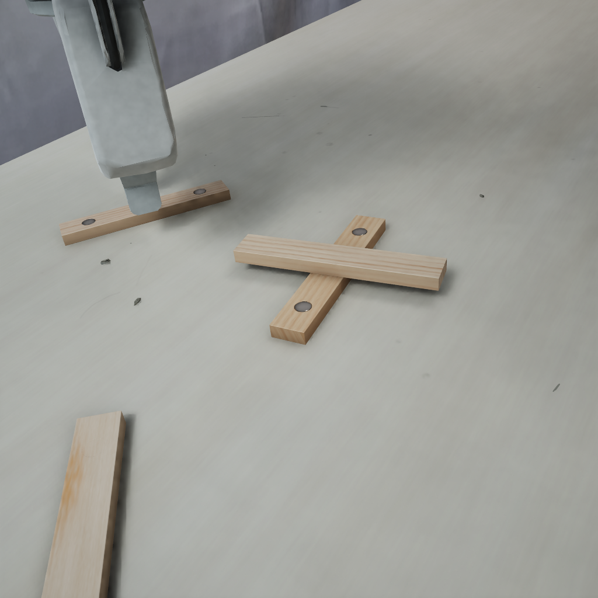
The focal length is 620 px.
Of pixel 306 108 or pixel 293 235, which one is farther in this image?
pixel 306 108

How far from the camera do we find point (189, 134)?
51.0 centimetres

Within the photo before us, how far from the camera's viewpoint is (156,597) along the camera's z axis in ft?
0.617

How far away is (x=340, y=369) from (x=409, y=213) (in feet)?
0.454

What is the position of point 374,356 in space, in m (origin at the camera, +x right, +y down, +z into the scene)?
(0.032, 0.025, 0.266)

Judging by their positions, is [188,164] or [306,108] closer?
[188,164]

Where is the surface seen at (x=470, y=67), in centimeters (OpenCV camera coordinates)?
(15.9, -21.4, 57.6)

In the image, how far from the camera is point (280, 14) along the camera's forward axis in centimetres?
92.7

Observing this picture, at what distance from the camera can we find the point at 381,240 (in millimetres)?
342

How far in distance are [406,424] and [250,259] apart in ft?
0.418

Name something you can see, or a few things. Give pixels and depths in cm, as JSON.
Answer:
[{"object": "plain wooden stick", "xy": [412, 274], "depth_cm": 28.7}]

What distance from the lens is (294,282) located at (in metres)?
0.318

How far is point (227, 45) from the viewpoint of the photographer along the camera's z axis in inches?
34.49

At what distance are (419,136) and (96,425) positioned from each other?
320 mm

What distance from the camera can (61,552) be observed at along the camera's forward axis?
0.642ft

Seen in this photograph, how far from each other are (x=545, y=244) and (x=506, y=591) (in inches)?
7.66

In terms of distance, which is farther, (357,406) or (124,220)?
(124,220)

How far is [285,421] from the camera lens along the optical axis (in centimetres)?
24.1
